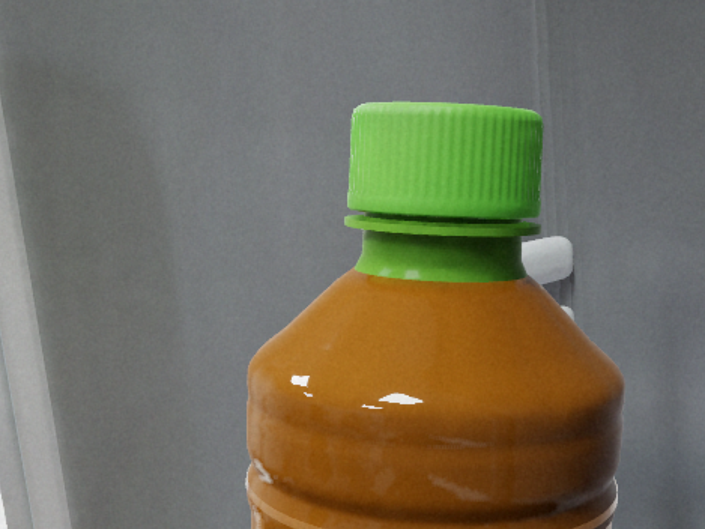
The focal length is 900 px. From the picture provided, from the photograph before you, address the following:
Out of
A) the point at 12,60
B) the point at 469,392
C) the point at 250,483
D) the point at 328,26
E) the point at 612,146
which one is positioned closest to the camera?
the point at 469,392

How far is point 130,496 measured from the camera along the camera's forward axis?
24.7 cm

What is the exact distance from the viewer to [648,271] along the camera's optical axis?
34.6 cm

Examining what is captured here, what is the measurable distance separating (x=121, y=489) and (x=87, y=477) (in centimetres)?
1.0

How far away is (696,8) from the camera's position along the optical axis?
317 mm

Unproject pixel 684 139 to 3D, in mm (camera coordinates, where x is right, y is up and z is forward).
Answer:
(122, 46, 327)

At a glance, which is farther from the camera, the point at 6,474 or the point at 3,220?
the point at 6,474

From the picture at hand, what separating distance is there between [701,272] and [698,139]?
49mm

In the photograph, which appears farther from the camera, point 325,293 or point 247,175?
point 247,175

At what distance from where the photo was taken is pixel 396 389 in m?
0.121

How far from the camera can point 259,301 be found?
27.3 cm

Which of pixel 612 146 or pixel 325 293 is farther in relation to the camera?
pixel 612 146

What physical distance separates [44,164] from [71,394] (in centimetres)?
5.8

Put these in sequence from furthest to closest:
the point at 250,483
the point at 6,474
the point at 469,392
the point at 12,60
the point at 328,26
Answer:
the point at 328,26 > the point at 6,474 > the point at 12,60 > the point at 250,483 > the point at 469,392

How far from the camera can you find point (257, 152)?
0.271 metres

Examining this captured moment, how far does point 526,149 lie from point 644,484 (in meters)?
0.268

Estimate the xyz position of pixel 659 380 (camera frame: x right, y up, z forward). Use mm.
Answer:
(122, -46, 349)

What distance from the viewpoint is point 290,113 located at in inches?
10.96

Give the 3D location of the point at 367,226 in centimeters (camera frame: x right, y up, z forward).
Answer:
(0.2, 0.6, 13.6)

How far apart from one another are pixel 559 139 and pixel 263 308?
0.154 metres

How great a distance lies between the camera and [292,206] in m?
0.280

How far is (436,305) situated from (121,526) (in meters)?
0.152

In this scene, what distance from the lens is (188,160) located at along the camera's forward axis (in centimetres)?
25.6
